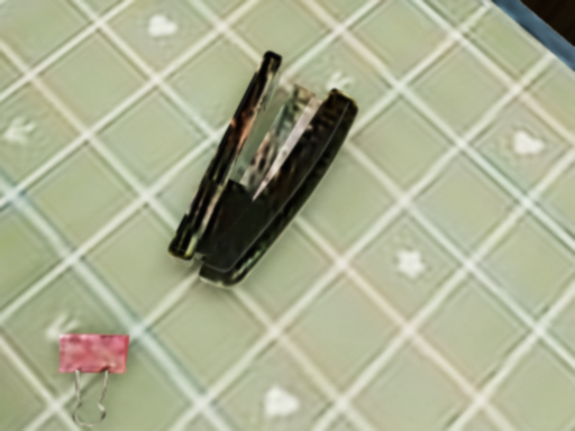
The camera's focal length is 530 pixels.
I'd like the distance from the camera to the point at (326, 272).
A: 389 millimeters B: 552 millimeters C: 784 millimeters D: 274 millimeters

D: 274 millimeters

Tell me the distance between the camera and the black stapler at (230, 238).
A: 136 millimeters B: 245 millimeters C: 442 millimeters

B: 245 millimeters

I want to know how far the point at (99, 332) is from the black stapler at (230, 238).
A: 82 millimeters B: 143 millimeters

A: 82 millimeters

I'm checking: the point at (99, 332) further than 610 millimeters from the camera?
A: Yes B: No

B: No

